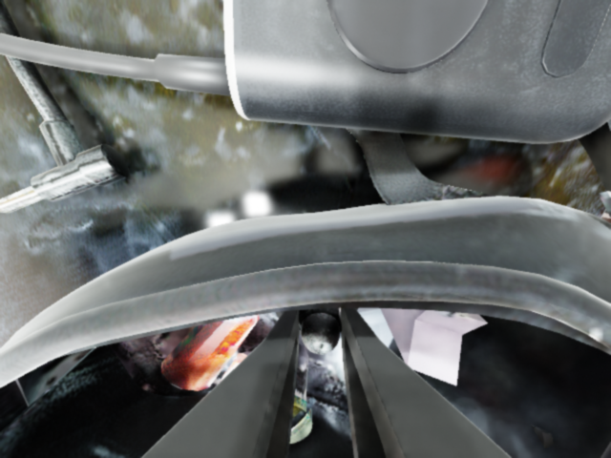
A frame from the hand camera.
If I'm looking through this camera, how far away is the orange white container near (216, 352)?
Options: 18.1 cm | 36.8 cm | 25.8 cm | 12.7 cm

12.7 cm

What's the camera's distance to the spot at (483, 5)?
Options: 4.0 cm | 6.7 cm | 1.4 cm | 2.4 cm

6.7 cm

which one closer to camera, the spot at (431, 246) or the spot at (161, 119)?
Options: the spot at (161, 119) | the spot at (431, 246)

the spot at (431, 246)

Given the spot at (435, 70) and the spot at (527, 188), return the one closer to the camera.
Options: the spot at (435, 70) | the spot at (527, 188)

the spot at (435, 70)

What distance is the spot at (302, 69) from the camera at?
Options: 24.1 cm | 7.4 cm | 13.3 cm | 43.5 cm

7.4 cm

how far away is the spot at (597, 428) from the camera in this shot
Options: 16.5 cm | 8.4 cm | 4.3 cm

8.4 cm

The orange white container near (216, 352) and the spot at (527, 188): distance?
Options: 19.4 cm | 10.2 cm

19.4 cm

